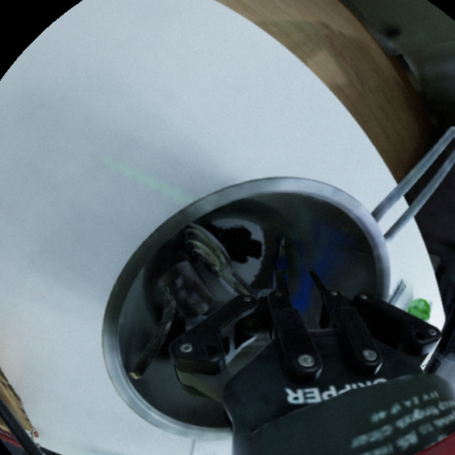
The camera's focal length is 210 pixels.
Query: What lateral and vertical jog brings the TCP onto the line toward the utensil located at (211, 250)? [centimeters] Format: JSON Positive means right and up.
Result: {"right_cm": -6.6, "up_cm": 2.2}
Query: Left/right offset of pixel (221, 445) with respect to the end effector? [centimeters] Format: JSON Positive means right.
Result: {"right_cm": -9.3}
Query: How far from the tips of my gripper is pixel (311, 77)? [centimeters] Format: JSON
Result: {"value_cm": 21.2}
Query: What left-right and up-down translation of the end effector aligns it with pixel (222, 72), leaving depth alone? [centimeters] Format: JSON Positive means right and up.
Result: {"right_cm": -5.9, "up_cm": 18.2}
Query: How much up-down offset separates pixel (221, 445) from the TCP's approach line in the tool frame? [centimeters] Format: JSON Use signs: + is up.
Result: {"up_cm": -35.4}
